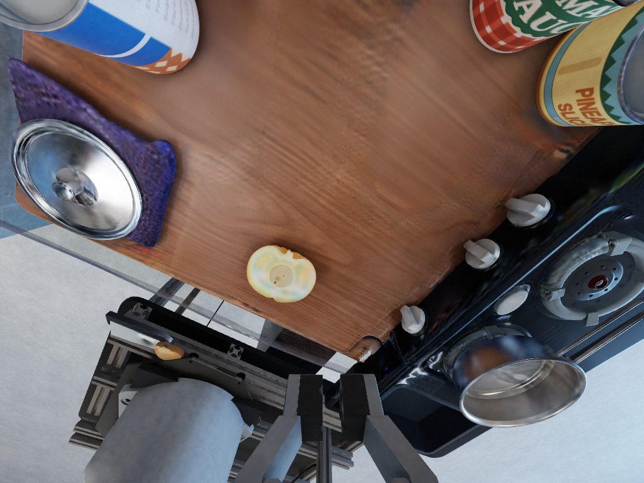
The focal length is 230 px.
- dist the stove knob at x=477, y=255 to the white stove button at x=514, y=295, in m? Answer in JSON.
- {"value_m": 0.044}
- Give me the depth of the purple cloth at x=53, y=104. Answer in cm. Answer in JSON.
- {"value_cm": 16.5}
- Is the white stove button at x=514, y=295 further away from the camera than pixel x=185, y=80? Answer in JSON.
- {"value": true}
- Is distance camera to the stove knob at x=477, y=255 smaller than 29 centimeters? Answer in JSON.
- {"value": true}
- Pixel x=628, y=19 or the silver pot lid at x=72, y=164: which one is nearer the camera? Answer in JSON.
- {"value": "pixel x=628, y=19"}
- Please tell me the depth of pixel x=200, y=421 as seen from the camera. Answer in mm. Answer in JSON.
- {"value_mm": 272}
